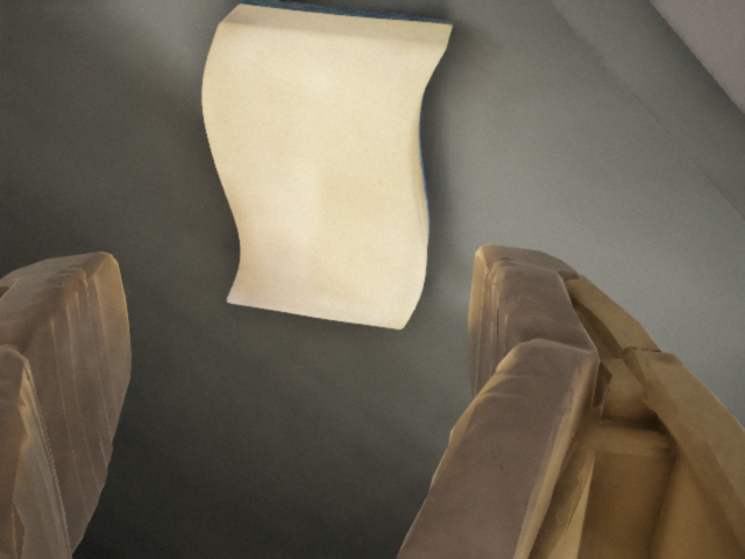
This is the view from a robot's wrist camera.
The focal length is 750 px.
I need the distance between the fingertips and the yellow sponge at x=346, y=155. Tell me briefly.
Around 121 mm to the yellow sponge at x=346, y=155.

How much should the hand move in the plane at right angles to the fingers to point right at the spot at pixel x=167, y=553? Answer in a sentence.
Adjust 110 mm to the left and 271 mm down.

At what distance from the camera does the spot at pixel x=213, y=425 appear? Answer in a sentence.
It's about 377 mm away.

Aligning with the spot at pixel x=213, y=425. Lateral correction? Vertical correction? Answer in a sentence.
Go 67 mm to the left and 159 mm down.

Sideways adjustment for the spot at pixel x=260, y=256? Reply in plain English.
Roughly 28 mm to the left for the spot at pixel x=260, y=256.

